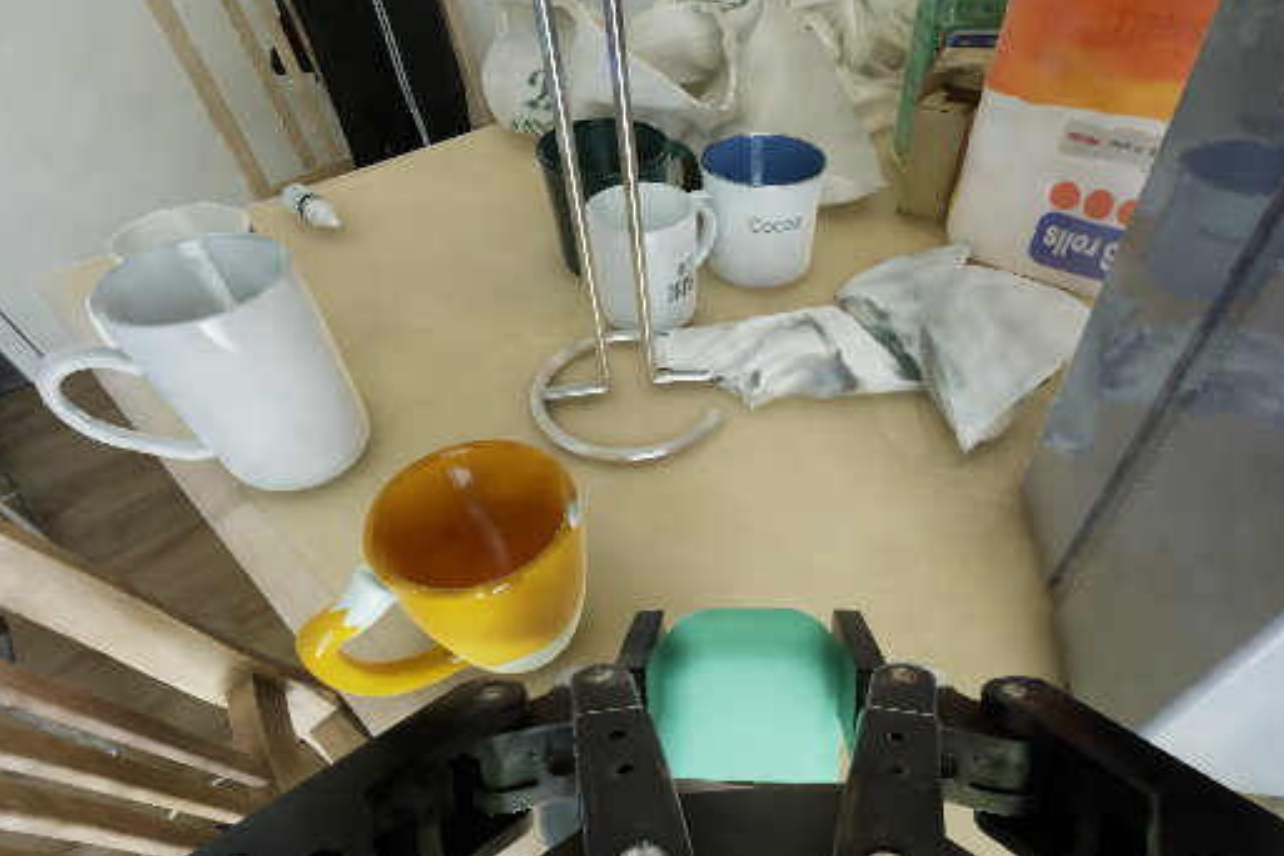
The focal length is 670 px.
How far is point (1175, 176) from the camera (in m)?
0.264
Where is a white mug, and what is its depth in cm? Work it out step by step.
Pixel: (754, 216)
Opposite edges: (739, 284), (766, 132)
Size in the image = sqrt((766 - 739)**2 + (284 - 132)**2) = 154 px
Actual size ~ 12.6 cm
Distance = focal length * actual size / size in the image = 670 * 12.6 / 154 = 54.8 cm
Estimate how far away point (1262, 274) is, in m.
0.215
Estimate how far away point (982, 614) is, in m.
0.358
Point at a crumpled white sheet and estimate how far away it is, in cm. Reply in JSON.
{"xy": [999, 344], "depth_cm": 42.6}
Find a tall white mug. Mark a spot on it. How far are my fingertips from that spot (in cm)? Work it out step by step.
Where the fingertips would meet: pixel (747, 646), depth ~ 17.3 cm
Tall white mug: pixel (188, 301), depth ~ 37.4 cm
Ahead = object depth - fingertip depth = 37.4 - 17.3 = 20.1 cm
Right of the fingertips ~ -30.6 cm
Down from the fingertips ~ -15.1 cm
Total distance = sqrt(ahead**2 + right**2 + down**2) = sqrt(20.1**2 + (-30.6)**2 + (-15.1)**2) = 39.6 cm
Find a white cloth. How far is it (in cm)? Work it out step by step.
Pixel: (734, 351)
Opposite edges: (784, 313), (792, 392)
Size in the image = sqrt((792 - 784)**2 + (392 - 313)**2) = 79 px
Actual size ~ 5.7 cm
Distance = focal length * actual size / size in the image = 670 * 5.7 / 79 = 48.3 cm
